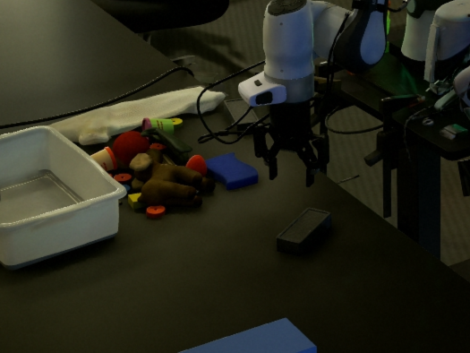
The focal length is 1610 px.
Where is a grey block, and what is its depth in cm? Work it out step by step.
Pixel: (310, 221)
Opposite edges: (293, 221), (315, 242)
Size in pixels = sqrt((315 - 293)^2 + (242 - 221)^2) = 30 px
True size: about 5.8 cm
Distance = focal length * true size / size in pixels = 1610 * 5.8 / 30 = 311.3 cm
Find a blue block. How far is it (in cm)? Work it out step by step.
Pixel: (226, 171)
Opposite edges: (210, 176), (251, 166)
Size in pixels = sqrt((251 - 210)^2 + (176 - 166)^2) = 42 px
True size: about 8.3 cm
Distance = focal length * true size / size in pixels = 1610 * 8.3 / 42 = 318.2 cm
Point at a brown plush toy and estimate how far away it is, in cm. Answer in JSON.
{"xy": [162, 180], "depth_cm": 306.5}
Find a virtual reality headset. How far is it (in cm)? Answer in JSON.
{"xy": [454, 43], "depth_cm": 306.6}
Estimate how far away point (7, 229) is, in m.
2.81
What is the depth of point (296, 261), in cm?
286.7
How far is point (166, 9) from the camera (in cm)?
482.3
